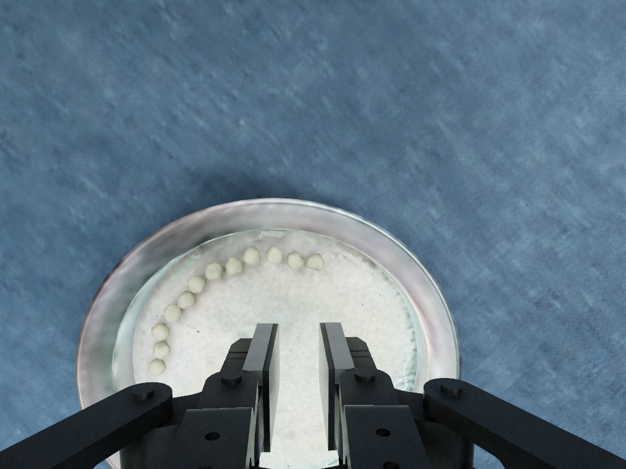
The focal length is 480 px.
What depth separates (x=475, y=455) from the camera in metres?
0.233

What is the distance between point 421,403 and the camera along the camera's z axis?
4.30 inches

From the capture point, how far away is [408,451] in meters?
0.075

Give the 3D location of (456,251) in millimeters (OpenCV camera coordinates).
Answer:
(62, 7, 206)

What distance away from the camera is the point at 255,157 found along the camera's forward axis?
0.632ft

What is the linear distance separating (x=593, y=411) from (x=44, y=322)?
25.6cm

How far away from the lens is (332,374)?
11.8 centimetres

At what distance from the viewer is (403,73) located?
0.186 metres

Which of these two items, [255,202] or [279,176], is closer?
[255,202]

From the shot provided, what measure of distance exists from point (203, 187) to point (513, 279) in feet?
0.456

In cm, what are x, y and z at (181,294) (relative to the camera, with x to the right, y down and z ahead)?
(-4.8, 2.2, 17.6)

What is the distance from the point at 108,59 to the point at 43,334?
0.396 feet

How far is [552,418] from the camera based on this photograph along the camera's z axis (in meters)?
0.229

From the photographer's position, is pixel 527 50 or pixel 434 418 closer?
pixel 434 418

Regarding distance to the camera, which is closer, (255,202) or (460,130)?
(255,202)

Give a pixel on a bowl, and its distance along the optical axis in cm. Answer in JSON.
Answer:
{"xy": [122, 328], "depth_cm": 16.9}

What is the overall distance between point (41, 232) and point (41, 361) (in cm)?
6.0

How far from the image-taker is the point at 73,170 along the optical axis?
7.54 inches
